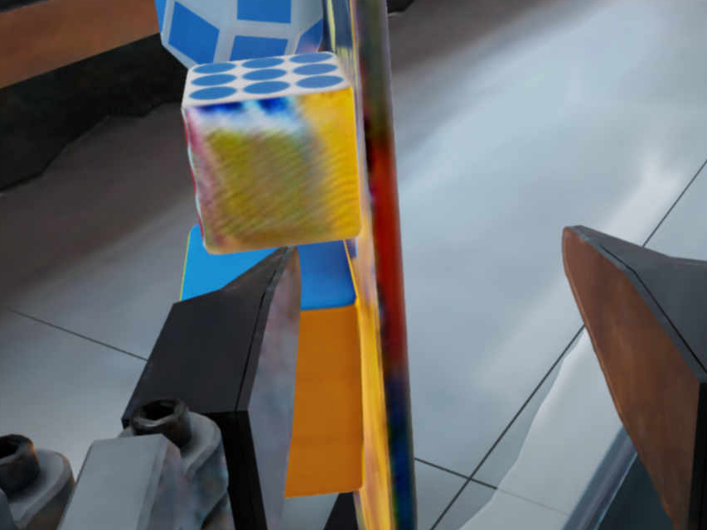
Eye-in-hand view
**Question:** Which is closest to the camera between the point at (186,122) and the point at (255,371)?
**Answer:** the point at (255,371)

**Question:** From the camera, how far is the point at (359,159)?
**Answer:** 172 millimetres

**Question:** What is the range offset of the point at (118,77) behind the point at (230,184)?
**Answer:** 1254 millimetres

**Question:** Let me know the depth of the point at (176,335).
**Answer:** 98 millimetres

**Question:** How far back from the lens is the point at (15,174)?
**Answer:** 1191 millimetres

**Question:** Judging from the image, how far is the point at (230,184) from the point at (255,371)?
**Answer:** 79 millimetres

